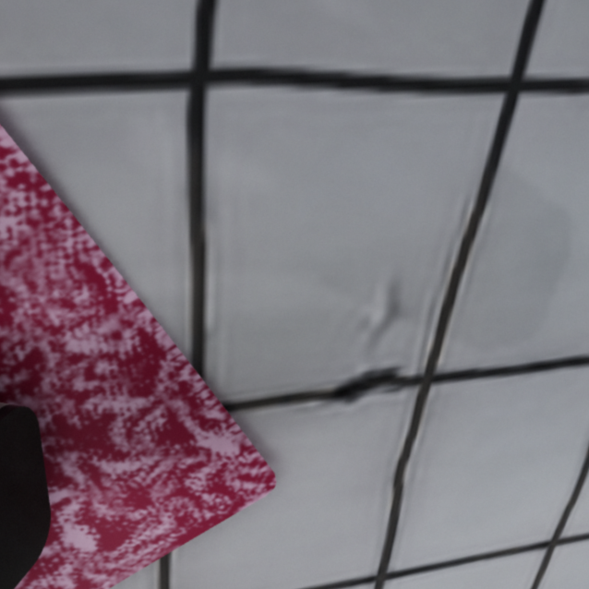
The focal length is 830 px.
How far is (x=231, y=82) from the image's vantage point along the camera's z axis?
91 mm

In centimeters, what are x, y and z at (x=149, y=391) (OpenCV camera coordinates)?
(-1.9, 1.3, 11.2)

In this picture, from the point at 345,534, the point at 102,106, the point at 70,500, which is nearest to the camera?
the point at 102,106

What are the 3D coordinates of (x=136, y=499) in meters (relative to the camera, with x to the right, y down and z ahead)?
(-0.023, 0.030, 0.121)

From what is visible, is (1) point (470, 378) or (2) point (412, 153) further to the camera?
(1) point (470, 378)

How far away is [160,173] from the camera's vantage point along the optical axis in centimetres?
9.5

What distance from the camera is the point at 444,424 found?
0.136m

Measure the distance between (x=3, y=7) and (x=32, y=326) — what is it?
0.124 ft

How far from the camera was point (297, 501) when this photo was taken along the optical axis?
136 millimetres

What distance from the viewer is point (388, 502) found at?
5.65 inches

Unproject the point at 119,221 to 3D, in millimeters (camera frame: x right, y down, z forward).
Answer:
(-20, -9, 97)

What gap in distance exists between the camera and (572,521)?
166 millimetres

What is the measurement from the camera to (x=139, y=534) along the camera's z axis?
12.5cm

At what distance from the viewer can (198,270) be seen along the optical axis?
4.10 inches

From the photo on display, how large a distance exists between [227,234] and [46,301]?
0.023 metres

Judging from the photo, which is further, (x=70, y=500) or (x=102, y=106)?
(x=70, y=500)

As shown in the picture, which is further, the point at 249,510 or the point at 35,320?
the point at 249,510

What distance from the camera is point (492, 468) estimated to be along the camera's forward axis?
0.483ft

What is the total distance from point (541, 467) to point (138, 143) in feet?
0.324

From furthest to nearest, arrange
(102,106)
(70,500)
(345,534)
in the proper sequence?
(345,534) > (70,500) > (102,106)

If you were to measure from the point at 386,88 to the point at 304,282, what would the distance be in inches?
1.09

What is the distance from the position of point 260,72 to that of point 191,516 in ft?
0.224

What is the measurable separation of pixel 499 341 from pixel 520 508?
45 millimetres
